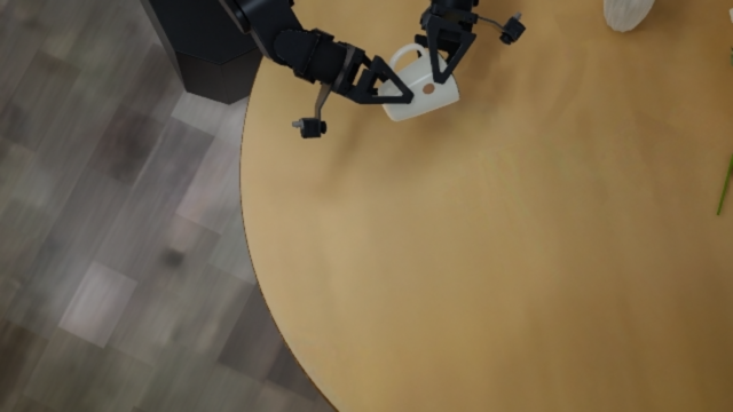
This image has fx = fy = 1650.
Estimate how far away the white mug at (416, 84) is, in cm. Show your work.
True span: about 9.3 cm
Edge pixels: (402, 47), (426, 111)
Span in the image = sqrt((426 - 402)^2 + (111 - 47)^2) = 68 px
Depth = focal length * true span / span in the image = 1650 * 9.3 / 68 = 225.7 cm
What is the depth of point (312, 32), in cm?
220.3
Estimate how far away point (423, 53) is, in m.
2.225
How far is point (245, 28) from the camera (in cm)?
215.7
